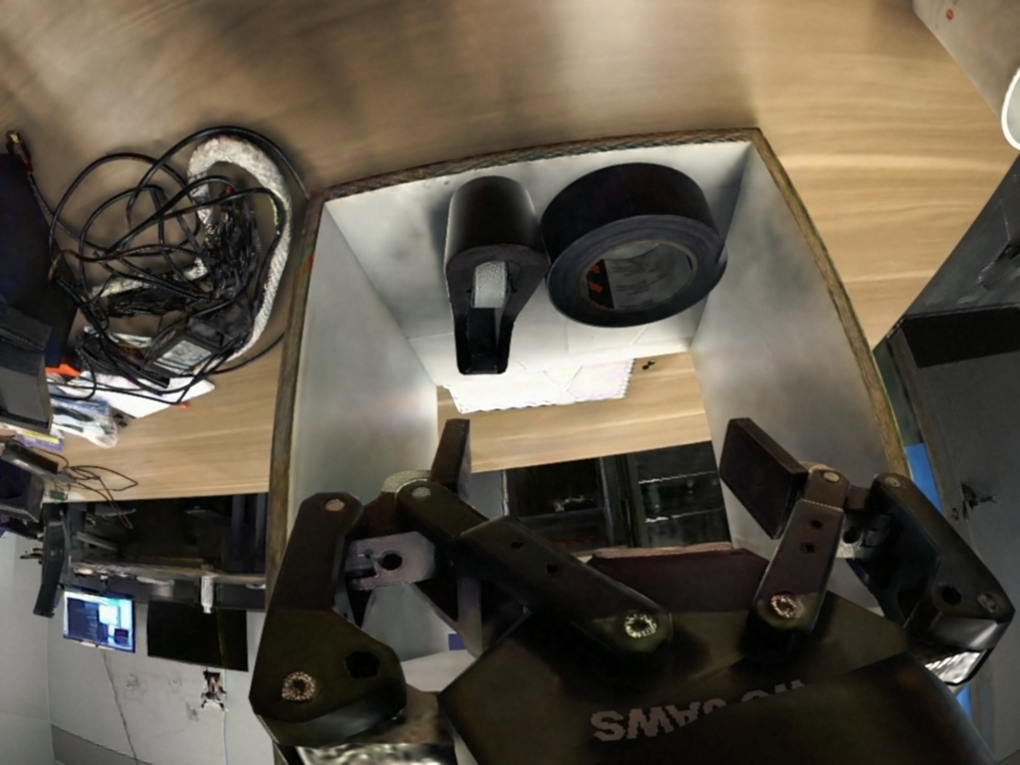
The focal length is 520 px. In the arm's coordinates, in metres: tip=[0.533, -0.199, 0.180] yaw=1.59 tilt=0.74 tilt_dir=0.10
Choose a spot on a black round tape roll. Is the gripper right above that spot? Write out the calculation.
Black round tape roll: at (612, 214)
Going straight down, the gripper lands at: (528, 72)
Offset right in the image ≈ 0.047 m
Offset up in the image ≈ -0.062 m
Image right, in the arm's axes = (cos(yaw), sin(yaw)) = (cos(1.59), sin(1.59)) = (-0.019, 1.000)
Image up, in the arm's axes = (-sin(yaw), cos(yaw)) = (-1.000, -0.019)
Move = offset right * image right + offset up * image up = 0.047 * (-0.019, 1.000) + (-0.062) * (-1.000, -0.019) = (0.061, 0.048) m
Target = tip + move = (0.533, -0.199) + (0.061, 0.048) = (0.594, -0.151) m
Distance to move = sqrt(0.061^2 + 0.048^2) = 0.078 m
Lined up (within 0.02 m)? 0.078 >= 0.02, so no
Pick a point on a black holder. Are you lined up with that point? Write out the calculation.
Black holder: at (476, 216)
Going straight down, the gripper lands at: (528, 72)
Offset right in the image ≈ -0.033 m
Offset up in the image ≈ -0.061 m
Image right, in the arm's axes = (cos(yaw), sin(yaw)) = (cos(1.59), sin(1.59)) = (-0.019, 1.000)
Image up, in the arm's axes = (-sin(yaw), cos(yaw)) = (-1.000, -0.019)
Move = offset right * image right + offset up * image up = -0.033 * (-0.019, 1.000) + (-0.061) * (-1.000, -0.019) = (0.062, -0.032) m
Target = tip + move = (0.533, -0.199) + (0.062, -0.032) = (0.595, -0.231) m
Distance to move = sqrt(0.062^2 + (-0.032)^2) = 0.070 m
Lined up (within 0.02 m)? 0.070 >= 0.02, so no
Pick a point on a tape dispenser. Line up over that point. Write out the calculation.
Tape dispenser: at (482, 309)
Going straight down, the gripper lands at: (528, 72)
Offset right in the image ≈ -0.031 m
Offset up in the image ≈ -0.149 m
Image right, in the arm's axes = (cos(yaw), sin(yaw)) = (cos(1.59), sin(1.59)) = (-0.019, 1.000)
Image up, in the arm's axes = (-sin(yaw), cos(yaw)) = (-1.000, -0.019)
Move = offset right * image right + offset up * image up = -0.031 * (-0.019, 1.000) + (-0.149) * (-1.000, -0.019) = (0.150, -0.028) m
Target = tip + move = (0.533, -0.199) + (0.150, -0.028) = (0.683, -0.227) m
Distance to move = sqrt(0.150^2 + (-0.028)^2) = 0.153 m
Lined up already (within 0.02 m)? 0.153 >= 0.02, so no
